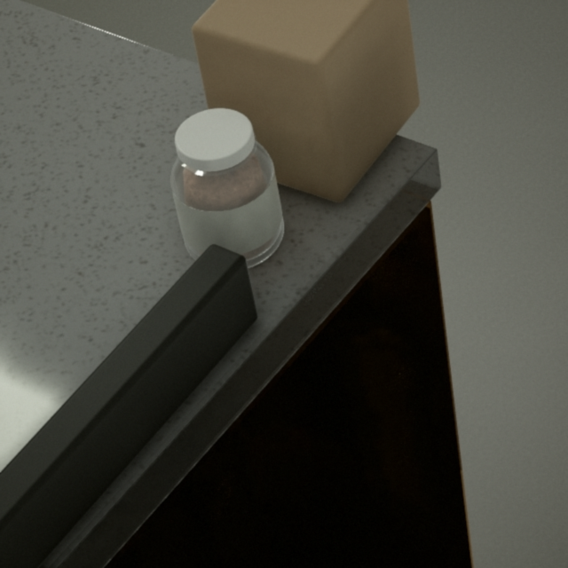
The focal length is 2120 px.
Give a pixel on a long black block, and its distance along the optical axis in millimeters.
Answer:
[160,367], 1139 millimeters

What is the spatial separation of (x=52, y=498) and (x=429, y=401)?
430 millimetres

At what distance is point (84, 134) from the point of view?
1348 millimetres

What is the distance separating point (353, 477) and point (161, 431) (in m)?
0.452

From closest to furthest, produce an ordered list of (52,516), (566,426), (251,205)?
1. (52,516)
2. (251,205)
3. (566,426)

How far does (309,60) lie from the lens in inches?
47.08

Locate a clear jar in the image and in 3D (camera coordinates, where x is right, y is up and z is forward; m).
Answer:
(219, 153), at (-0.036, 0.073, 1.189)

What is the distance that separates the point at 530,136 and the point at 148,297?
139.7 centimetres

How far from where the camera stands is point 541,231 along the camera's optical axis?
245.2cm

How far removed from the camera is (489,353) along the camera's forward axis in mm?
2330

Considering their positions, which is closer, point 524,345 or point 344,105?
point 344,105

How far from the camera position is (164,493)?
1179 millimetres

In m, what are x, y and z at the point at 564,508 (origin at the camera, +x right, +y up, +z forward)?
(0.287, -0.229, 2.168)

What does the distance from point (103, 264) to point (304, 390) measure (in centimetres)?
32.7

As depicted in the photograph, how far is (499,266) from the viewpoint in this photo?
7.944 feet

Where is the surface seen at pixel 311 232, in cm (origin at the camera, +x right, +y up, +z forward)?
(1.7, 3.1, 125.7)

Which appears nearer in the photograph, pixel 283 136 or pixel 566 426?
pixel 283 136

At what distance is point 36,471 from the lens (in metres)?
1.085

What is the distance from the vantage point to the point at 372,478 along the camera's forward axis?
157.9 centimetres
